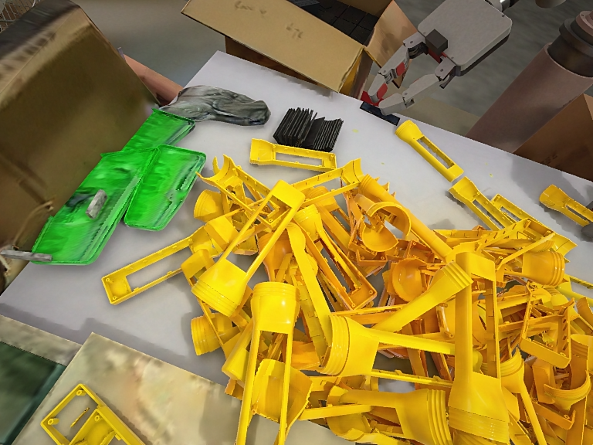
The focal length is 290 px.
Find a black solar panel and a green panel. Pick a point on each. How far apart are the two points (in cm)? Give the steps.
Black solar panel: pixel (391, 120), depth ≈ 66.9 cm
Green panel: pixel (67, 236), depth ≈ 39.4 cm
Gap across the image ≈ 58.5 cm
Depth gap = 66.9 - 39.4 = 27.5 cm
Straight-line distance = √(gap across the image² + depth gap²) = √(58.5² + 27.5²) = 64.6 cm
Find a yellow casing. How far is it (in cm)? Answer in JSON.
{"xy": [224, 178], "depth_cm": 44.1}
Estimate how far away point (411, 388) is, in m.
0.396
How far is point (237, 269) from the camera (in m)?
0.314
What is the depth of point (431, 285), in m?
0.295
